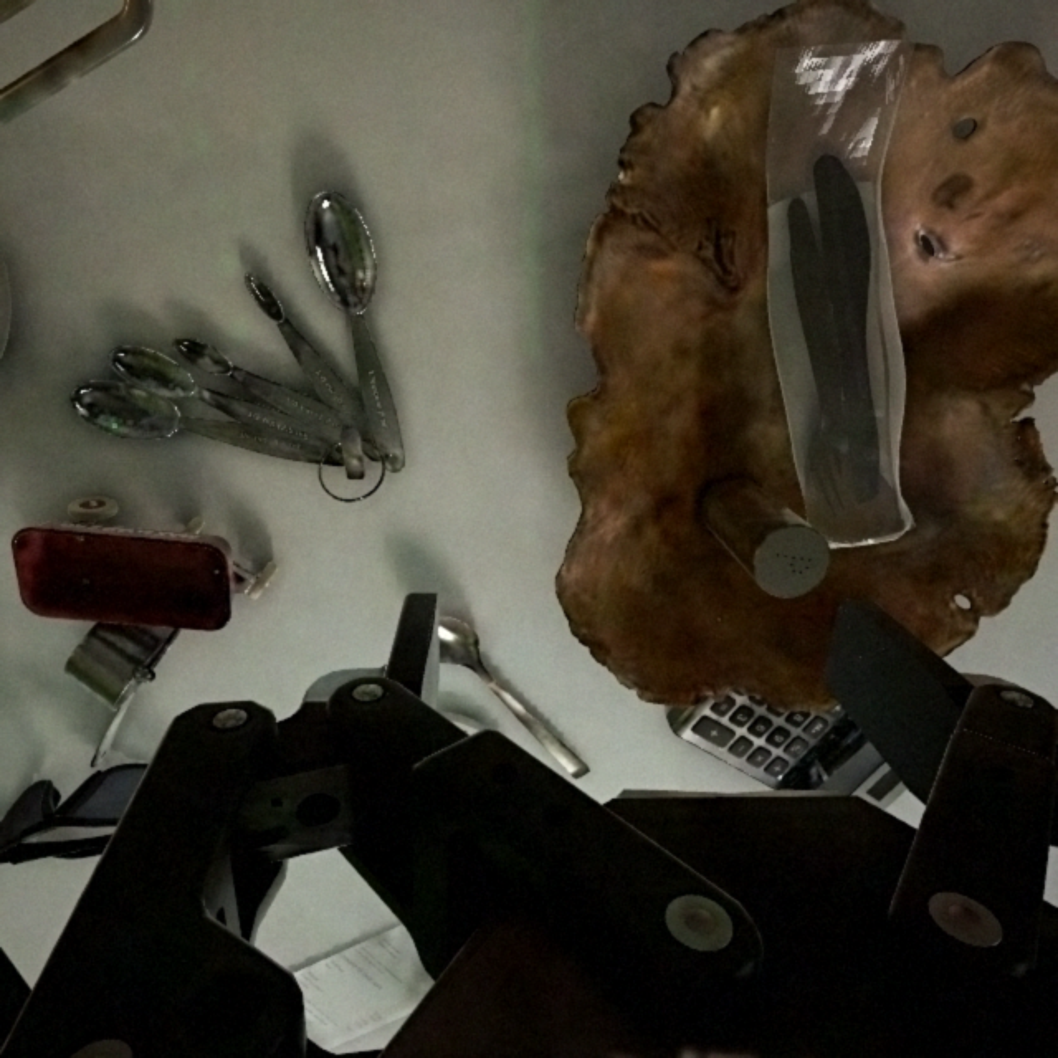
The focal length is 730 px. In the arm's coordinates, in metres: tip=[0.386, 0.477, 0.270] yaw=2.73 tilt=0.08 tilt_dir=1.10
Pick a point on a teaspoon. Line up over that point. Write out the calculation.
Teaspoon: pixel (455, 637)
Spot straight below the gripper: (557, 388)
Gap right in the picture ≈ -0.050 m
Gap up in the picture ≈ -0.145 m
Picture right, in the arm's axes = (cos(yaw), sin(yaw)) = (cos(2.73), sin(2.73)) = (-0.916, 0.400)
Picture up, in the arm's axes = (-sin(yaw), cos(yaw)) = (-0.400, -0.916)
Move = gap right × picture right + gap up × picture up = -0.050 × (-0.916, 0.400) + (-0.145) × (-0.400, -0.916) = (0.104, 0.113) m
Target = tip + move = (0.386, 0.477) + (0.104, 0.113) = (0.490, 0.590) m
Length of the move = √(0.104² + 0.113²) = 0.154 m
Already lined up (within 0.02 m)? 0.154 ≥ 0.02, so no
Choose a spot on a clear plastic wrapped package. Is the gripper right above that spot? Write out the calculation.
Clear plastic wrapped package: pixel (810, 161)
Spot straight below the gripper: (557, 388)
Gap right in the picture ≈ 0.085 m
Gap up in the picture ≈ 0.102 m
Picture right, in the arm's axes = (cos(yaw), sin(yaw)) = (cos(2.73), sin(2.73)) = (-0.916, 0.400)
Picture up, in the arm's axes = (-sin(yaw), cos(yaw)) = (-0.400, -0.916)
Move = gap right × picture right + gap up × picture up = 0.085 × (-0.916, 0.400) + 0.102 × (-0.400, -0.916) = (-0.119, -0.059) m
Target = tip + move = (0.386, 0.477) + (-0.119, -0.059) = (0.267, 0.418) m
Length of the move = √((-0.119)² + (-0.059)²) = 0.133 m
Lined up (within 0.02 m)? 0.133 ≥ 0.02, so no
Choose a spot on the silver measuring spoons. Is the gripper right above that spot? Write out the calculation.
Silver measuring spoons: pixel (138, 405)
Spot straight below the gripper: (557, 388)
Gap right in the picture ≈ -0.205 m
Gap up in the picture ≈ -0.015 m
Picture right, in the arm's axes = (cos(yaw), sin(yaw)) = (cos(2.73), sin(2.73)) = (-0.916, 0.400)
Picture up, in the arm's axes = (-sin(yaw), cos(yaw)) = (-0.400, -0.916)
Move = gap right × picture right + gap up × picture up = -0.205 × (-0.916, 0.400) + (-0.015) × (-0.400, -0.916) = (0.194, -0.068) m
Target = tip + move = (0.386, 0.477) + (0.194, -0.068) = (0.580, 0.409) m
Length of the move = √(0.194² + (-0.068)²) = 0.206 m
Lined up (within 0.02 m)? 0.206 ≥ 0.02, so no
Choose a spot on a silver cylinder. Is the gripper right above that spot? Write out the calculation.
Silver cylinder: pixel (728, 506)
Spot straight below the gripper: (557, 388)
Gap right in the picture ≈ 0.081 m
Gap up in the picture ≈ -0.044 m
Picture right, in the arm's axes = (cos(yaw), sin(yaw)) = (cos(2.73), sin(2.73)) = (-0.916, 0.400)
Picture up, in the arm's axes = (-sin(yaw), cos(yaw)) = (-0.400, -0.916)
Move = gap right × picture right + gap up × picture up = 0.081 × (-0.916, 0.400) + (-0.044) × (-0.400, -0.916) = (-0.057, 0.073) m
Target = tip + move = (0.386, 0.477) + (-0.057, 0.073) = (0.329, 0.550) m
Length of the move = √((-0.057)² + 0.073²) = 0.093 m
Lined up (within 0.02 m)? 0.093 ≥ 0.02, so no
